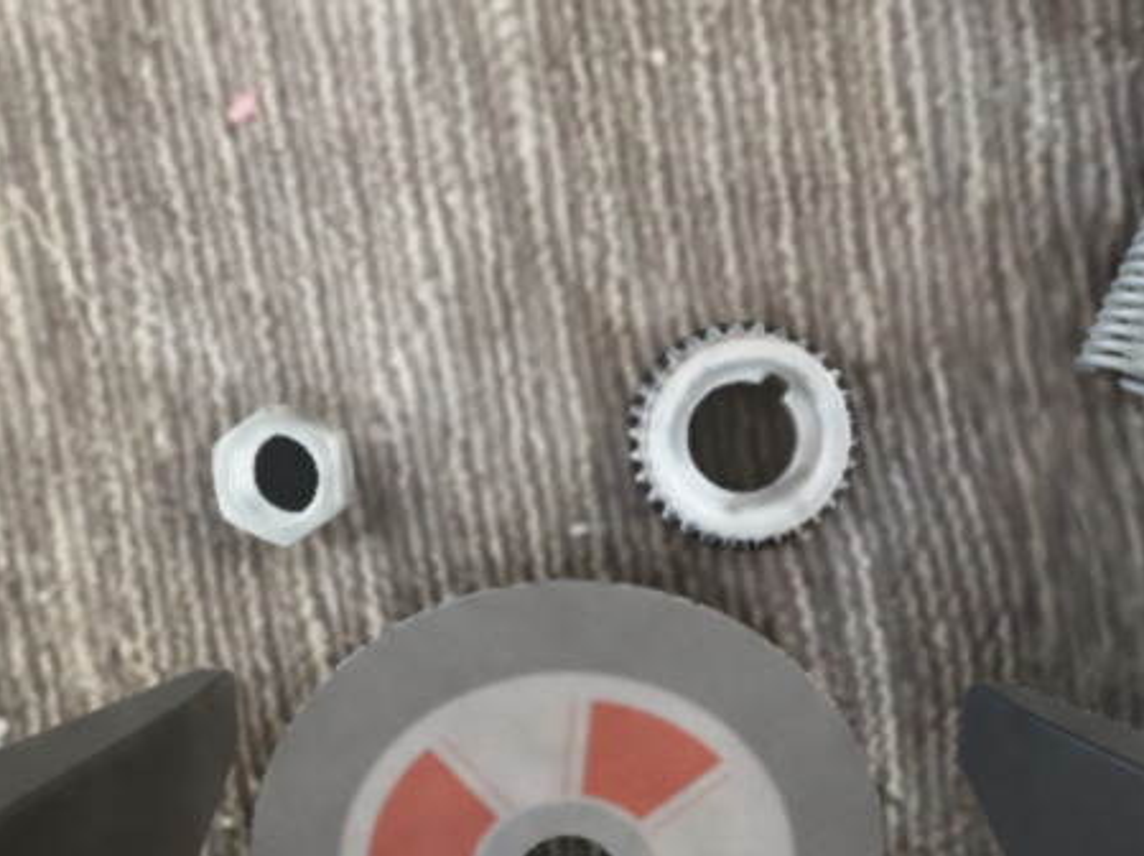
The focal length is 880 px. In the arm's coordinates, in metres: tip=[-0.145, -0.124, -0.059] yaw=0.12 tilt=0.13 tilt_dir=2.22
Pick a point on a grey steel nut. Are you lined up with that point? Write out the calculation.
Grey steel nut: at (278, 449)
Where the gripper would land: (599, 658)
Offset right in the image ≈ -0.051 m
Offset up in the image ≈ 0.028 m
Image right, in the arm's axes = (cos(yaw), sin(yaw)) = (cos(0.12), sin(0.12)) = (0.993, 0.120)
Image up, in the arm's axes = (-sin(yaw), cos(yaw)) = (-0.120, 0.993)
Move = offset right × image right + offset up × image up = -0.051 × (0.993, 0.120) + 0.028 × (-0.120, 0.993) = (-0.054, 0.022) m
Target = tip + move = (-0.145, -0.124) + (-0.054, 0.022) = (-0.199, -0.102) m
Distance to move = √((-0.054)² + 0.022²) = 0.058 m
Lined up (within 0.02 m)? 0.058 ≥ 0.02, so no
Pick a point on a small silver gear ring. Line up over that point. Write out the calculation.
Small silver gear ring: at (747, 411)
Where the gripper would land: (599, 658)
Offset right in the image ≈ 0.021 m
Offset up in the image ≈ 0.036 m
Image right, in the arm's axes = (cos(yaw), sin(yaw)) = (cos(0.12), sin(0.12)) = (0.993, 0.120)
Image up, in the arm's axes = (-sin(yaw), cos(yaw)) = (-0.120, 0.993)
Move = offset right × image right + offset up × image up = 0.021 × (0.993, 0.120) + 0.036 × (-0.120, 0.993) = (0.017, 0.038) m
Target = tip + move = (-0.145, -0.124) + (0.017, 0.038) = (-0.128, -0.086) m
Distance to move = √(0.017² + 0.038²) = 0.042 m
Lined up before moving (within 0.02 m)? 0.042 ≥ 0.02, so no
